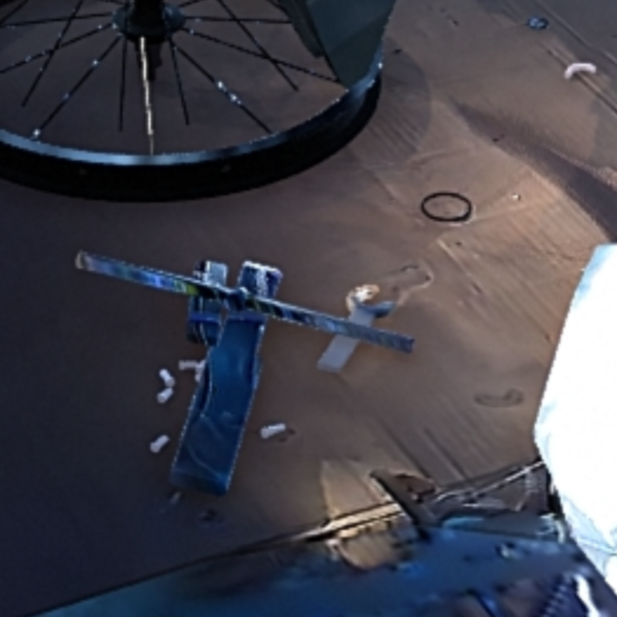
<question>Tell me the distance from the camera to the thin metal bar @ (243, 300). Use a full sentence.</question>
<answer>The depth of the thin metal bar @ (243, 300) is 5.1ft.</answer>
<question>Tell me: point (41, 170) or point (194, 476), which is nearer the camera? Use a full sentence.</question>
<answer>Of point (41, 170) and point (194, 476), nearest the camera position is point (194, 476).</answer>
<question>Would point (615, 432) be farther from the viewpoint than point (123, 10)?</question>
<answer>no</answer>
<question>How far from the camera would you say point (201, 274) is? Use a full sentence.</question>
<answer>The camera's distance to point (201, 274) comes out to 5.2ft.</answer>
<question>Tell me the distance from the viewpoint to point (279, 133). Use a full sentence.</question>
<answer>Point (279, 133) sits 5.6ft from the camera.</answer>
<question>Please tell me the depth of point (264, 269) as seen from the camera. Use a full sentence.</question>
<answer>Relative to the camera, point (264, 269) sits at a depth of 5.3ft.</answer>
